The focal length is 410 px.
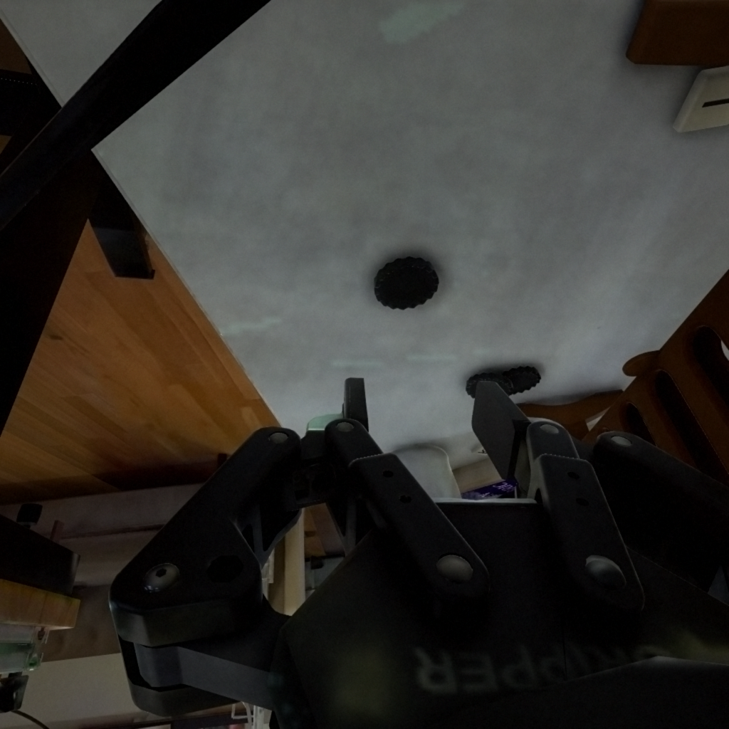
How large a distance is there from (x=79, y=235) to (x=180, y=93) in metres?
0.507

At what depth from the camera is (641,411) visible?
0.219 meters

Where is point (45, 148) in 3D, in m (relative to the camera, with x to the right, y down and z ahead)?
(-0.021, -0.014, 0.027)

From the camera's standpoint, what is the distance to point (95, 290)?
1.012 m

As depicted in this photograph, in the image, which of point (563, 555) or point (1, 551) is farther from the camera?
point (1, 551)

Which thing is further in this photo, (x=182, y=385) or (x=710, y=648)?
(x=182, y=385)

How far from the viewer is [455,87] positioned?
13.7 cm

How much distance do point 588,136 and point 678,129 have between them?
0.031 m

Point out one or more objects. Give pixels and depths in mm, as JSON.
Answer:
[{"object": "black disc", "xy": [389, 282], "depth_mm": 203}]

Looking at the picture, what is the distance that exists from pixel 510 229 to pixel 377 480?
0.481ft

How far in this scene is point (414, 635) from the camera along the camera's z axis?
0.064 metres

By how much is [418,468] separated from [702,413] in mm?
235

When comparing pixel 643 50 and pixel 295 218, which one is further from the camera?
pixel 295 218

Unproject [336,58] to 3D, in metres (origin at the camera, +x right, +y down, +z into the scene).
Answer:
(-0.009, -0.094, 0.127)

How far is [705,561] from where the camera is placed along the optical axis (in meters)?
0.103

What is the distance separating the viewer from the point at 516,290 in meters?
0.224

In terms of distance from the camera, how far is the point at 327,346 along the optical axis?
25.0cm

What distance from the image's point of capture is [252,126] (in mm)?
141
